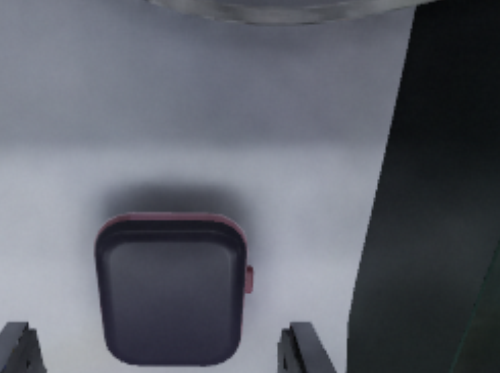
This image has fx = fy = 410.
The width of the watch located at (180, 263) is 39 mm.
